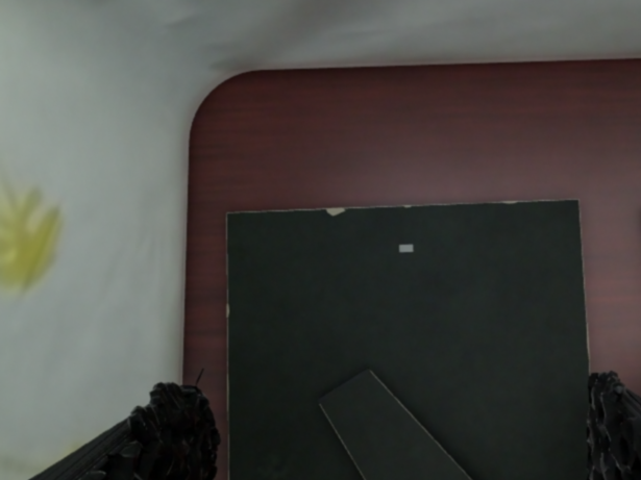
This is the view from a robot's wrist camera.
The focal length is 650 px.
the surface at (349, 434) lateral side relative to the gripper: Left
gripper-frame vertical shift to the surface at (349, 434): Down by 7.5 in
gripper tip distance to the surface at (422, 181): 11.2 in
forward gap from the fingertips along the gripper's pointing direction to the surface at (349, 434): 7.4 in
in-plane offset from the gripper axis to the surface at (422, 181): Right by 0.4 in, down by 3.0 in
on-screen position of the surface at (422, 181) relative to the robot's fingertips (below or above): Above
